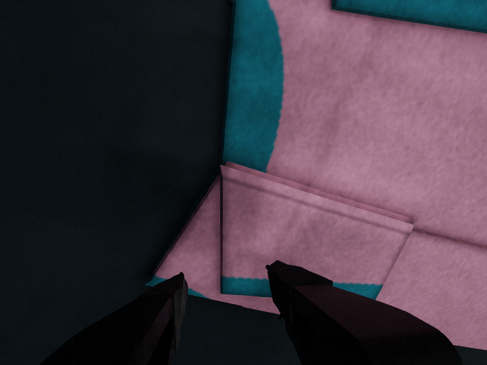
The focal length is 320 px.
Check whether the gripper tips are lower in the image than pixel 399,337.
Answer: Nope.
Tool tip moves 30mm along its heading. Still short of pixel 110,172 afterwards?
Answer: Yep.
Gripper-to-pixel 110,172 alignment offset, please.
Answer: 58mm to the left, 34mm up.
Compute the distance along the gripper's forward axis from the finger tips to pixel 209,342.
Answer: 48mm.
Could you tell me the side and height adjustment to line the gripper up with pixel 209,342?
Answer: 8mm to the left, 97mm down.
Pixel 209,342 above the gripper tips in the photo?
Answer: Nope.
